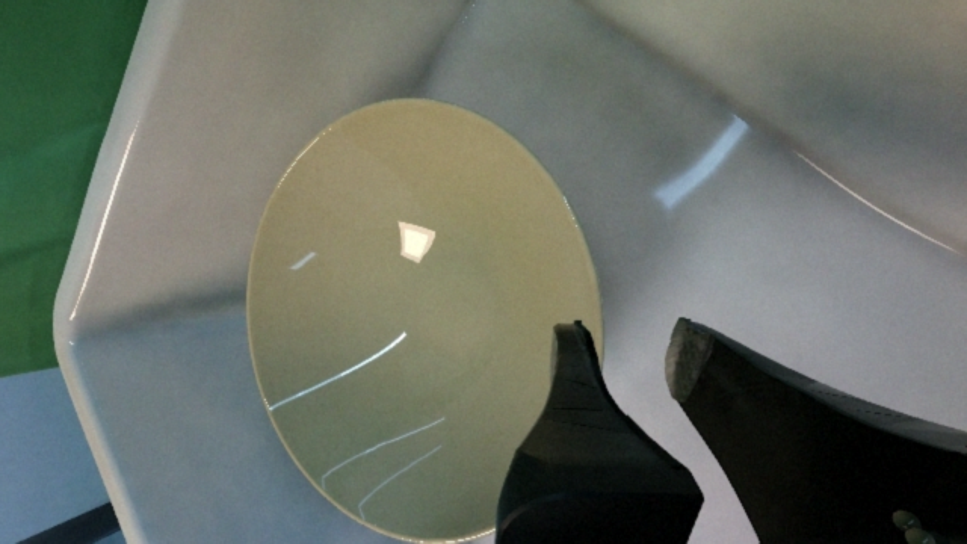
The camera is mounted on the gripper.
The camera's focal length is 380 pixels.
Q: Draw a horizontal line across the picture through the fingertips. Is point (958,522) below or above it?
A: below
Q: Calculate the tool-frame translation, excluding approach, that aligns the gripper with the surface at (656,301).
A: right by 5.2 centimetres; down by 3.3 centimetres
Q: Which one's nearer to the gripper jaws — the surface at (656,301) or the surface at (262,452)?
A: the surface at (656,301)
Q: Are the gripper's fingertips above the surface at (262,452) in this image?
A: yes
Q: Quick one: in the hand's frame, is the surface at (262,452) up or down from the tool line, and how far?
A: down by 14.9 centimetres
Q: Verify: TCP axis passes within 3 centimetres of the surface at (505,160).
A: no
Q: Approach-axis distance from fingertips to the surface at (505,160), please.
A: 8.0 centimetres
